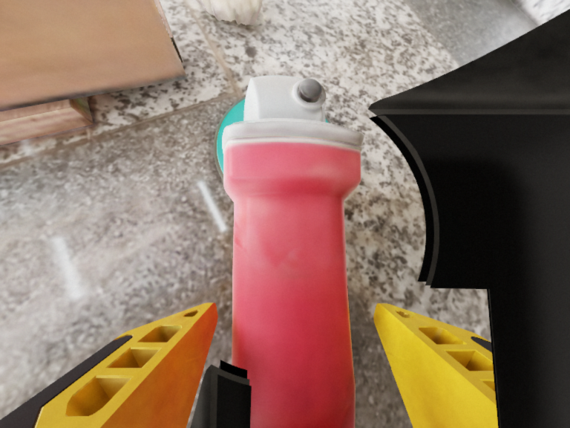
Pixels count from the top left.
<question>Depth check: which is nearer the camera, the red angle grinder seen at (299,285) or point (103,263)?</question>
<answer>The red angle grinder seen at (299,285).</answer>
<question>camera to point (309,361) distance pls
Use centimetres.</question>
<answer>7cm.</answer>
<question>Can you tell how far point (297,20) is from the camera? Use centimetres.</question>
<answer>24cm.</answer>
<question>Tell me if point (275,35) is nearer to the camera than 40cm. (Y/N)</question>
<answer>Y.</answer>
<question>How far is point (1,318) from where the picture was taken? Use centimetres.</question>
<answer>12cm.</answer>
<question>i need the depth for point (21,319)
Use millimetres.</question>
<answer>125mm.</answer>
